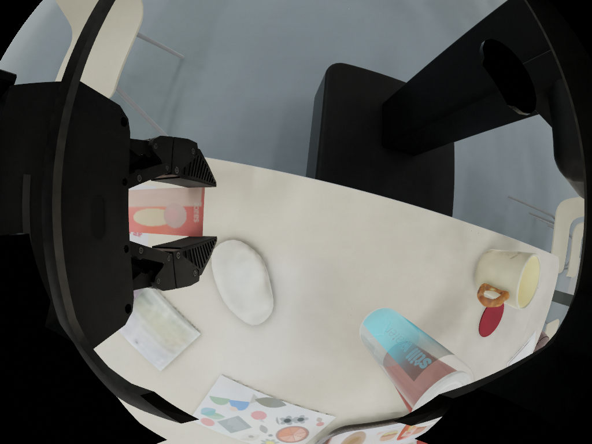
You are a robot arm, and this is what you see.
Out of the clear water bottle near (444, 370) and the red round coaster near (491, 322), the one further from the camera is the red round coaster.
The vector from the flat square package near (169, 336) to the spot at pixel (36, 258) has a length of 11.4 inches.
Measured from the camera, the closer of the cream mug near (502, 274) and the small red packet near (158, 208) is the small red packet.
Looking through the camera, the colourful patterned sheet near (222, 411) is about 10.8 inches away.
The depth of the flat square package near (169, 336) is 10.1 inches.
Along the camera's viewing axis, the spot at pixel (222, 419) is 10.8 inches out.
The spot at pixel (455, 44) lies at roughly 12.7 inches from the camera.
From where the picture was taken, the spot at pixel (321, 147) is about 27.6 inches away.
